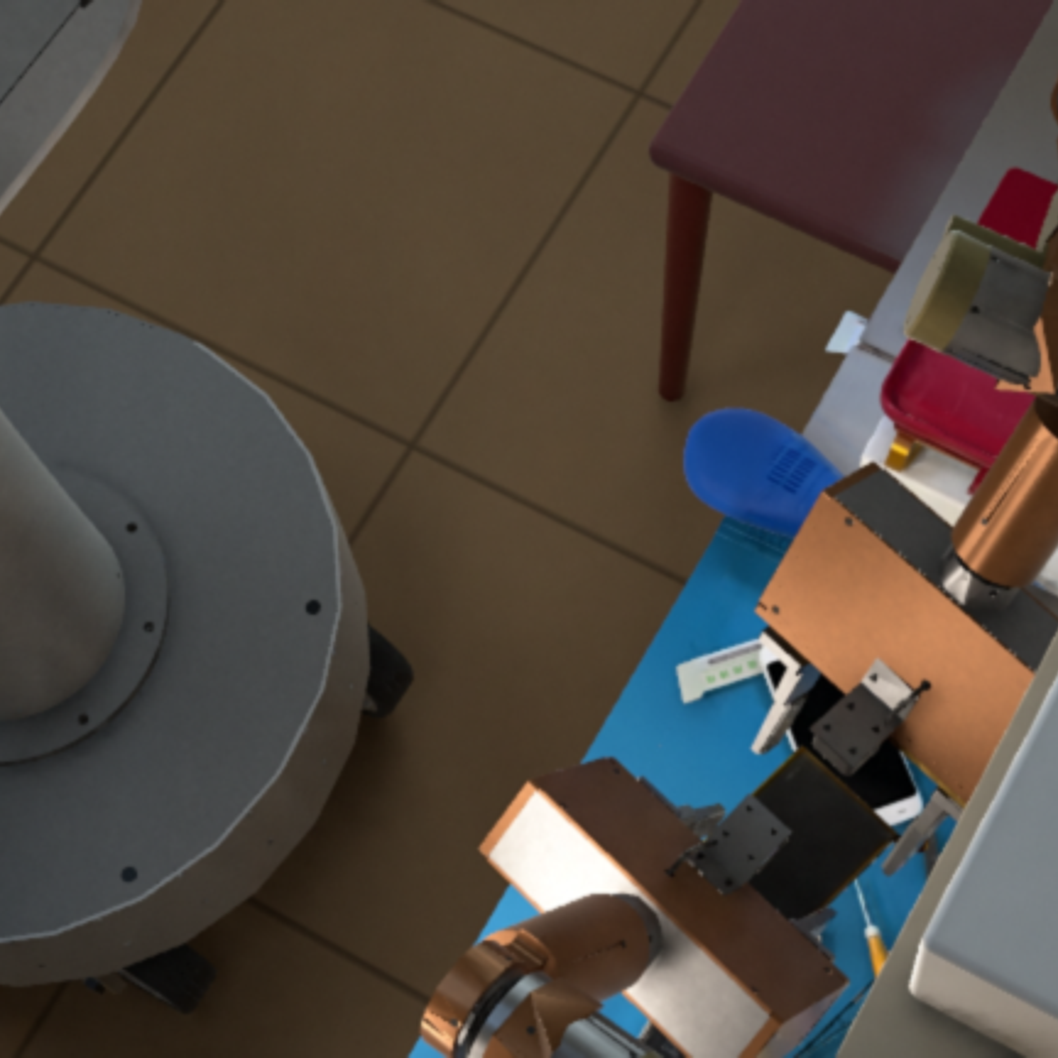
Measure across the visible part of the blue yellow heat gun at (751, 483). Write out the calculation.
True span: about 6.4 cm
Endpoints: (734, 519), (781, 423)
Span in pixels = sqrt((781 - 734)^2 + (519 - 423)^2) = 107 px
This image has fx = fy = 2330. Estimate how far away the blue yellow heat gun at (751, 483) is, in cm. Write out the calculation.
Depth = focal length * true span / span in pixels = 2330 * 6.4 / 107 = 139.4 cm
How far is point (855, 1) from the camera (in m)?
1.89
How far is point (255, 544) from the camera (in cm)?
184.1
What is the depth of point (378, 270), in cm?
232.1
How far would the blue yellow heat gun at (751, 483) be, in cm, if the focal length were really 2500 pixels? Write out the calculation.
Depth = focal length * true span / span in pixels = 2500 * 6.4 / 107 = 149.5 cm
